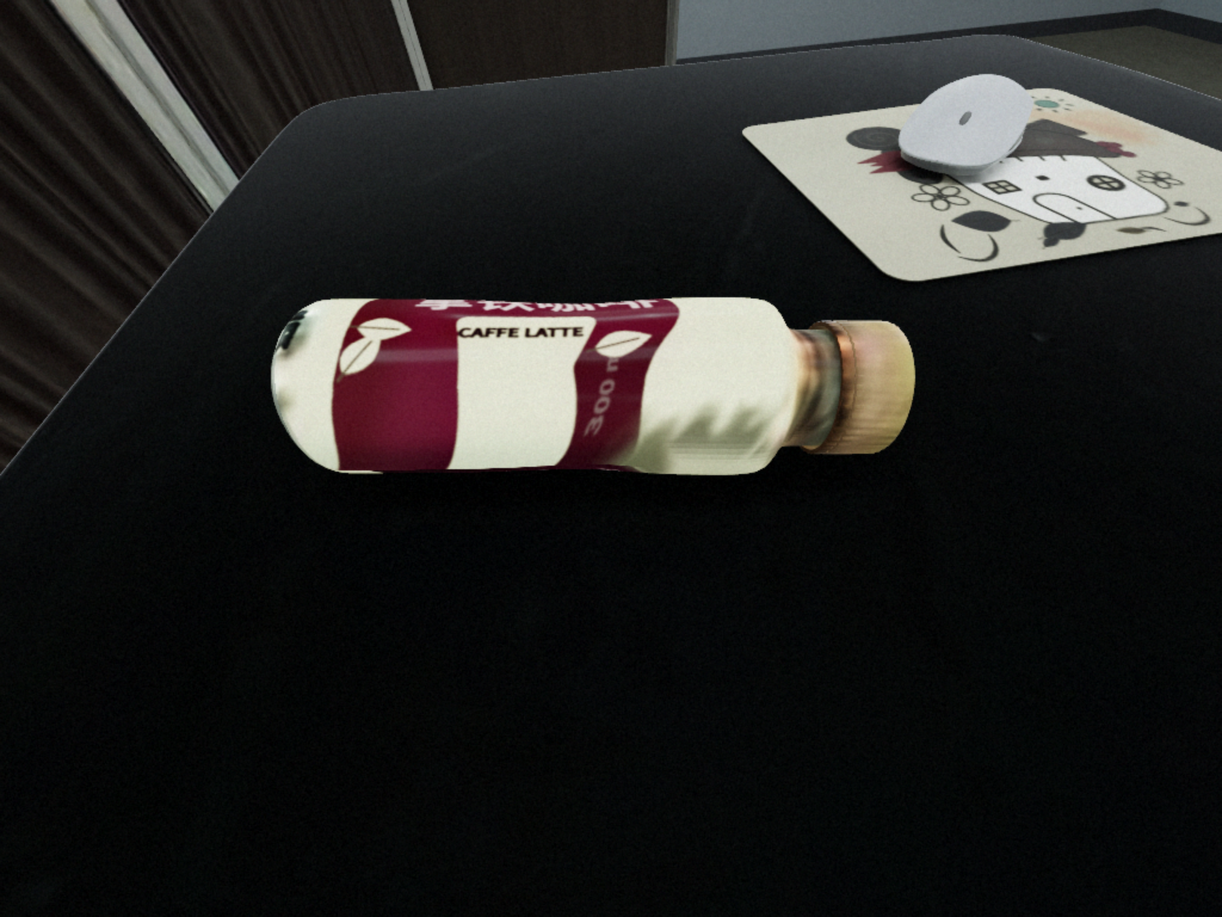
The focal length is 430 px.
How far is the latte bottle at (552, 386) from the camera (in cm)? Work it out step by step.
Physical span ≈ 15.2 cm
Endpoints: (271, 386), (839, 386)
Span in pixels = 839 - 271 = 568 px
Depth = focal length · physical span / span in pixels = 430 · 15.2 / 568 = 11.5 cm
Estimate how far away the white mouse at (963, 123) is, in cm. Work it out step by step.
Physical span ≈ 6.0 cm
Endpoints: (933, 93), (1001, 161)
Span in pixels = √((1001 - 933)² + (161 - 93)²) = 96 px
Depth = focal length · physical span / span in pixels = 430 · 6.0 / 96 = 26.9 cm
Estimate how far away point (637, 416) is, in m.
0.112
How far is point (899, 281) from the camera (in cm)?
20.4
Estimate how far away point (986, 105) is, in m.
0.245
